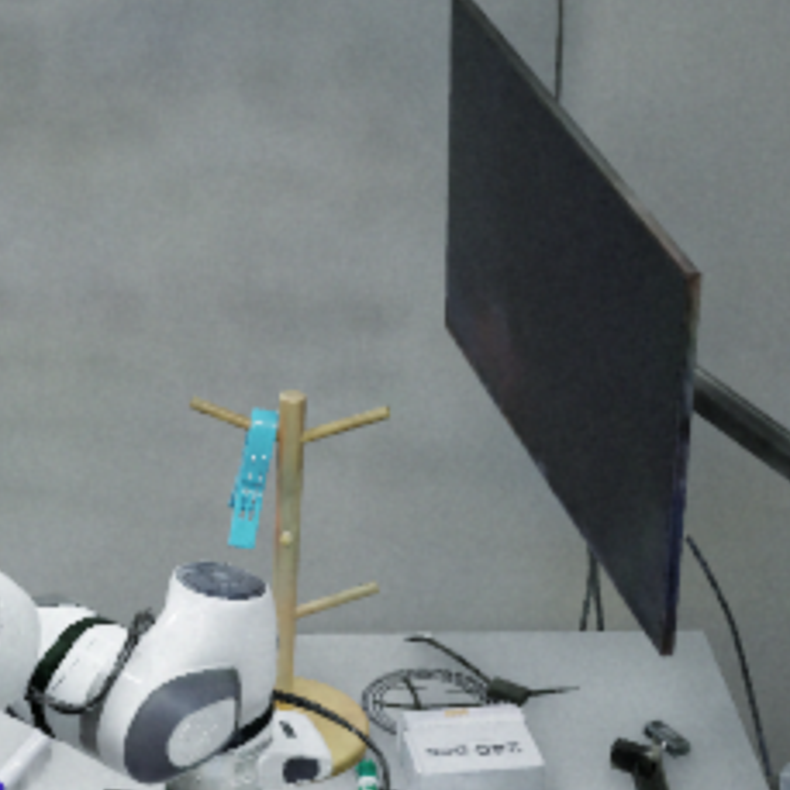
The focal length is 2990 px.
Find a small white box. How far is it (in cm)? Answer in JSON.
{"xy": [501, 743], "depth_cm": 266.9}
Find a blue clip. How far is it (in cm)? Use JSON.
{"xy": [257, 450], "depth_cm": 258.7}
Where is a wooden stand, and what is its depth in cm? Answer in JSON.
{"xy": [291, 460], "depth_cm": 259.5}
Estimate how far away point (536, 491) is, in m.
3.47
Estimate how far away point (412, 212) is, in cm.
330.0
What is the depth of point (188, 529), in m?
3.48
